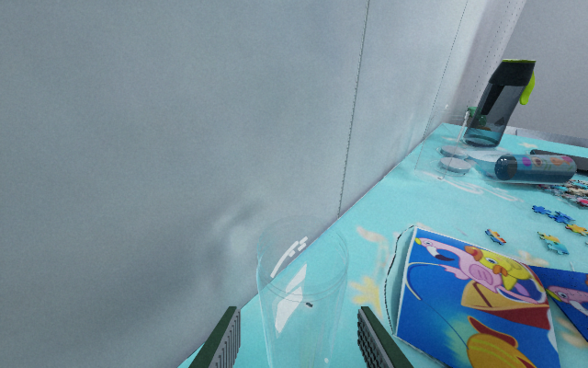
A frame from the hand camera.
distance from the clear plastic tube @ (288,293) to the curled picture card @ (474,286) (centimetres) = 20.0
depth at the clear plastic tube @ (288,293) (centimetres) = 9.1
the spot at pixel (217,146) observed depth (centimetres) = 12.6
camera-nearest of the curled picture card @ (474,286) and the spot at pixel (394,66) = curled picture card @ (474,286)
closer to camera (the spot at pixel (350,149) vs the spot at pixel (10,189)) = spot at pixel (10,189)
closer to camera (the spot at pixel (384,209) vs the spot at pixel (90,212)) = spot at pixel (90,212)
